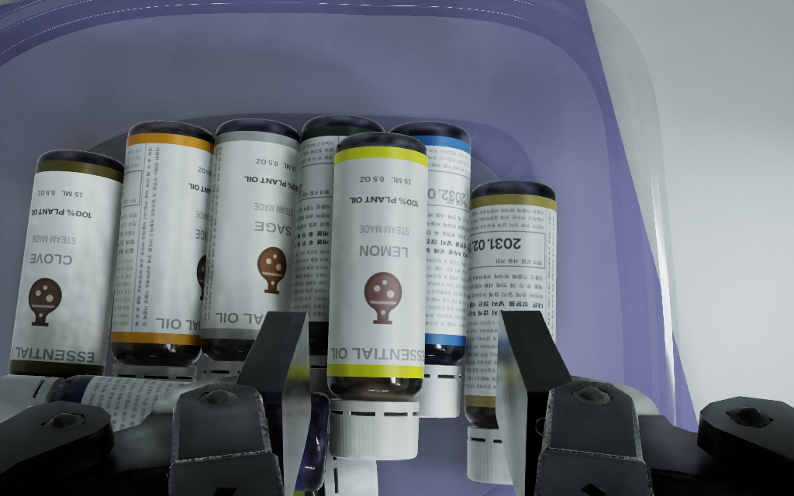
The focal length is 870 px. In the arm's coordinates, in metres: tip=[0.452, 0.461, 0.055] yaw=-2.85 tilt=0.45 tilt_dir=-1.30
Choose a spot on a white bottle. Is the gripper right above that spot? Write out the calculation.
White bottle: pixel (397, 196)
Where the gripper would land: (400, 362)
Error right in the image ≈ -0.001 m
Error up in the image ≈ 0.040 m
Image right, in the arm's axes = (cos(yaw), sin(yaw)) = (cos(-2.85), sin(-2.85)) = (-0.958, -0.287)
Image up, in the arm's axes = (-sin(yaw), cos(yaw)) = (0.287, -0.958)
Move = error right × image right + error up × image up = -0.001 × (-0.958, -0.287) + 0.040 × (0.287, -0.958) = (0.012, -0.038) m
New position = tip + move = (0.452, 0.461) + (0.012, -0.038) = (0.464, 0.423) m
Length of the move = √(0.012² + (-0.038)²) = 0.040 m
Lined up (within 0.02 m)? 0.040 ≥ 0.02, so no
